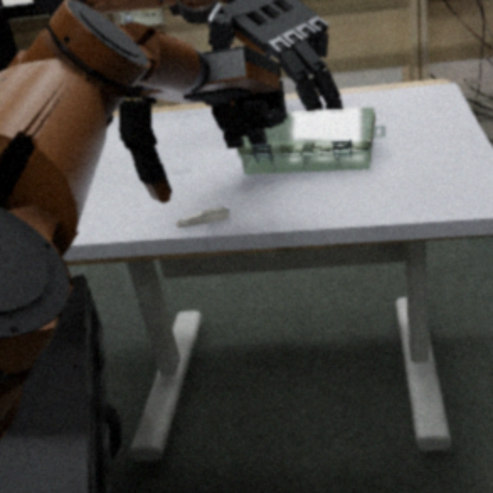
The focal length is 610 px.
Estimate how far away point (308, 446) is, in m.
1.241
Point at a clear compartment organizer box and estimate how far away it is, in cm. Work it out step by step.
Location: (310, 137)
Endpoints: (244, 144), (383, 137)
Apparent size = √((383 - 244)² + (144 - 137)²) = 139 px
Actual size ≈ 20.4 cm
Distance = focal length × actual size / apparent size = 610 × 20.4 / 139 = 89.5 cm
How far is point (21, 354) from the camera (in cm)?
23.6
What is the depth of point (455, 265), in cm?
172.5
